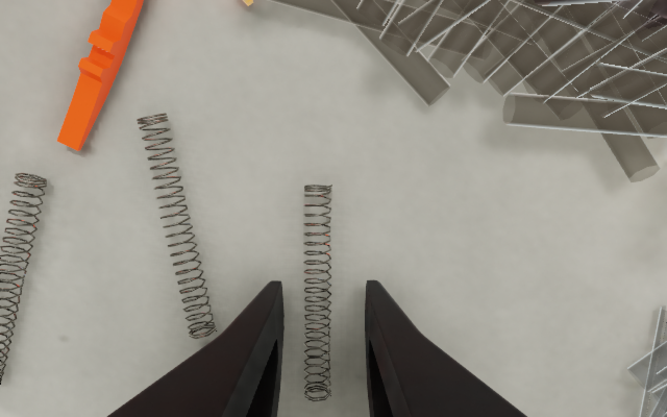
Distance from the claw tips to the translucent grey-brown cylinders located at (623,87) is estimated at 3.3 inches.
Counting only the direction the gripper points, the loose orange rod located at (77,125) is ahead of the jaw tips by 0.6 inches.
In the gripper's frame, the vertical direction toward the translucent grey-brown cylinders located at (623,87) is up.
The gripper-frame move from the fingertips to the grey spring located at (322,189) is 0.0 inches left, 0.9 inches up and 0.6 inches forward.
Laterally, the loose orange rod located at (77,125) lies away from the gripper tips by 2.3 inches left.
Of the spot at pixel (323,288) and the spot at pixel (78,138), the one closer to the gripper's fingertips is the spot at pixel (323,288).
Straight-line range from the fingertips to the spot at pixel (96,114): 2.9 inches.
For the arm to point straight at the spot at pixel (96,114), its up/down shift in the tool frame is 1.7 inches up.
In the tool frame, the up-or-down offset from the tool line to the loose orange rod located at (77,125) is 1.6 inches up.
